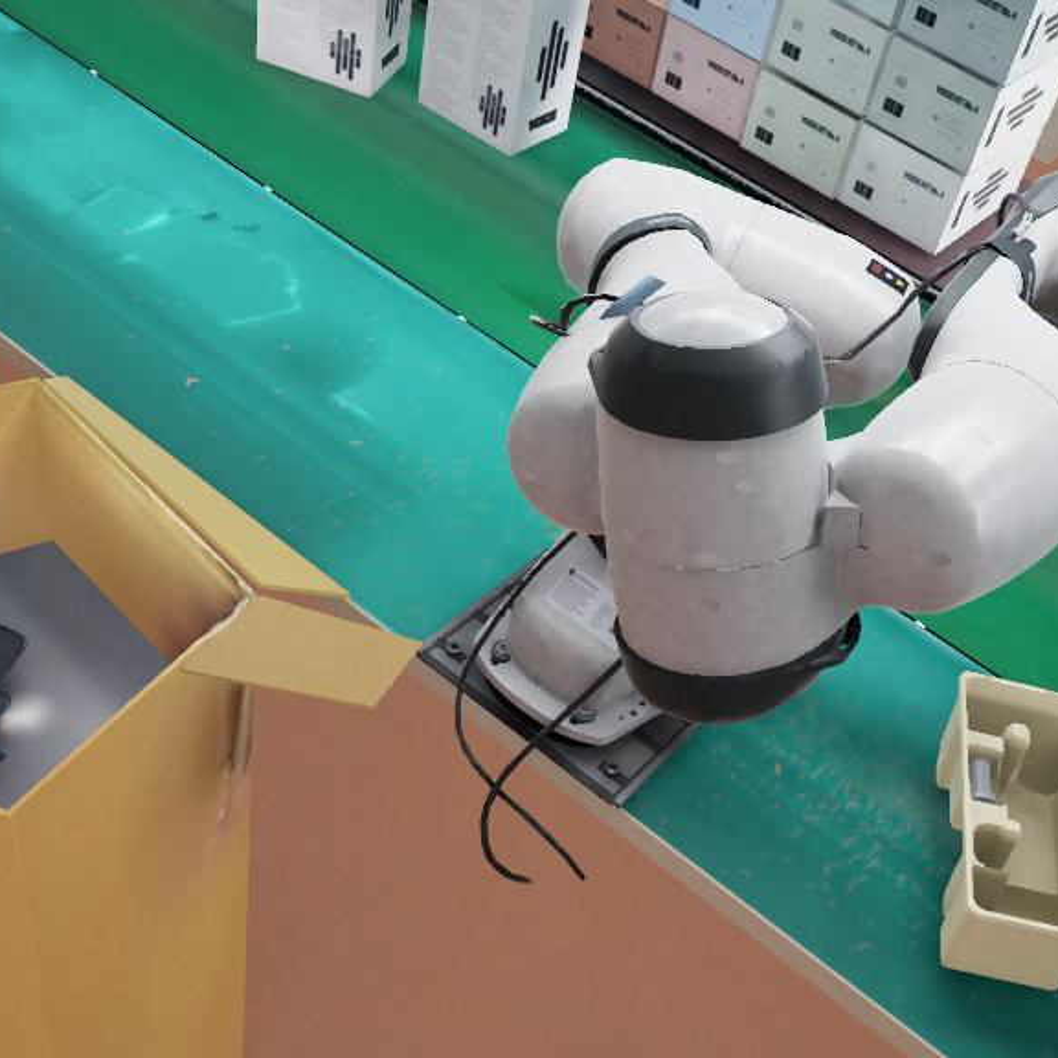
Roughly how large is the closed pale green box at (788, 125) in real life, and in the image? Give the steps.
Actual size ≈ 14.8 cm
Opposite edges: (749, 104), (850, 158)
Apparent size = √((850 − 749)² + (158 − 104)²) = 115 px
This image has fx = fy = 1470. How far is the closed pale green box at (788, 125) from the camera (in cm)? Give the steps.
Distance = focal length × actual size ÷ apparent size = 1470 × 14.8 ÷ 115 = 189.2 cm
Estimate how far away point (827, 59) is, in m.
1.733
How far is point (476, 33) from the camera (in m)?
1.668
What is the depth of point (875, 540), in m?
0.680
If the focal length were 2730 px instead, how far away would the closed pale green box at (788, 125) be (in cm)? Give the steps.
Distance = focal length × actual size ÷ apparent size = 2730 × 14.8 ÷ 115 = 351.3 cm
